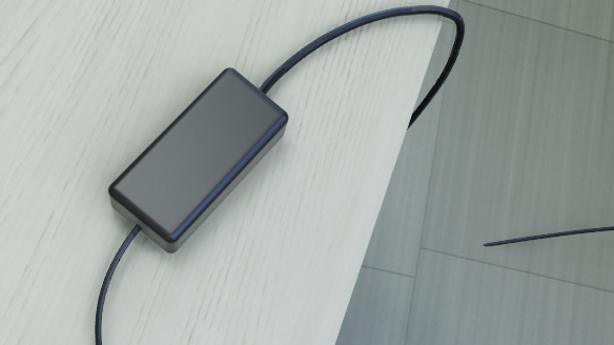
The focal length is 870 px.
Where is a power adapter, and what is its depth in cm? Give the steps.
Position in the image: (195, 180)
Edges: (165, 128), (232, 190)
Apparent size = √((232 - 165)² + (190 - 128)²) = 91 px
Actual size ≈ 5.3 cm
Depth = focal length · actual size / apparent size = 870 · 5.3 / 91 = 50.7 cm
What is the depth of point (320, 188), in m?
0.557
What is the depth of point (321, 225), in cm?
55.2
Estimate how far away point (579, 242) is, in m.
1.424
